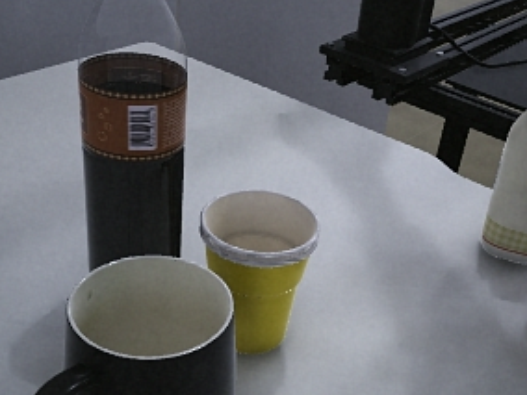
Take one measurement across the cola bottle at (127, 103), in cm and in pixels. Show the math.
True size ~ 6.0 cm
Edge pixels: (79, 103), (186, 103)
Size in pixels = 186 - 79 = 107 px
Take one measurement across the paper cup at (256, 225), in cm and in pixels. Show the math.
True size ~ 7.3 cm
Edge pixels: (200, 225), (320, 225)
Size in pixels = 320 - 200 = 120 px
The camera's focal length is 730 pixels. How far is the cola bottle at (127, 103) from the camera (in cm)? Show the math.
Depth = focal length * true size / size in pixels = 730 * 6.0 / 107 = 40.9 cm
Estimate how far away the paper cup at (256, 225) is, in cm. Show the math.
Depth = focal length * true size / size in pixels = 730 * 7.3 / 120 = 44.4 cm
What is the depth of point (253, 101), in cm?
81.2
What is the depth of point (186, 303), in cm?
41.3
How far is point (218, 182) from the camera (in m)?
0.65
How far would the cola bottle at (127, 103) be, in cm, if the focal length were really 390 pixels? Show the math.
Depth = focal length * true size / size in pixels = 390 * 6.0 / 107 = 21.9 cm
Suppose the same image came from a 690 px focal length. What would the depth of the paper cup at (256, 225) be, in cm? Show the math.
Depth = focal length * true size / size in pixels = 690 * 7.3 / 120 = 42.0 cm
